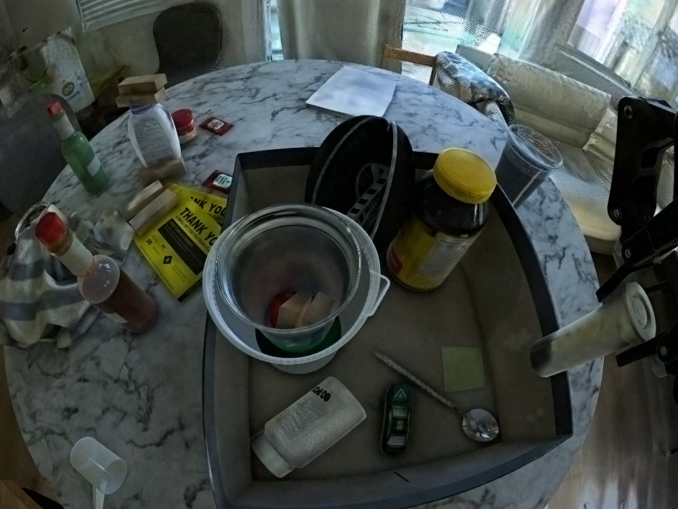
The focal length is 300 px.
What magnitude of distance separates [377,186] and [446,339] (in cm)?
18.4

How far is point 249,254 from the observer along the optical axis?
0.728ft

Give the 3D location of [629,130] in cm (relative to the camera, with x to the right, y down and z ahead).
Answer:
(11.5, -4.9, 7.1)

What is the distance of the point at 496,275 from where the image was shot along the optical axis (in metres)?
0.299

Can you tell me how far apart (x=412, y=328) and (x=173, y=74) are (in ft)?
5.639

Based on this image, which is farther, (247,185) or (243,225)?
(247,185)

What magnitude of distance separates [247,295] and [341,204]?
162mm

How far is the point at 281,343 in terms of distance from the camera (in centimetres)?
23.3

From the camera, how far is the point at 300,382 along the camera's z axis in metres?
0.278

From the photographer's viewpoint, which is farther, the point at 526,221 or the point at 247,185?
the point at 526,221

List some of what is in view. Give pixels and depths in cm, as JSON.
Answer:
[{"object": "plastic bottle", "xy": [150, 140], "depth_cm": 35.8}, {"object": "whitish cylindrical container", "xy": [592, 336], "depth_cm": 11.5}, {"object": "red capped bottle", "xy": [108, 278], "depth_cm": 21.2}, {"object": "toy car", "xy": [392, 413], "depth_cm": 25.2}, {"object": "clear cup", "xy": [249, 289], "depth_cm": 24.2}]

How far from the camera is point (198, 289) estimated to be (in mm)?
323

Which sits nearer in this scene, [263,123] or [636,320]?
[636,320]

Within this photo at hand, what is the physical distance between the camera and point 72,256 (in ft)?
0.568

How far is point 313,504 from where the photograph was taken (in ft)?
0.508

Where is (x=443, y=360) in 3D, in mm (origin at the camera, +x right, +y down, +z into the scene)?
(113, 114, 298)

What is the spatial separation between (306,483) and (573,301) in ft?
1.412

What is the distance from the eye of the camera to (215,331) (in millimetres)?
200
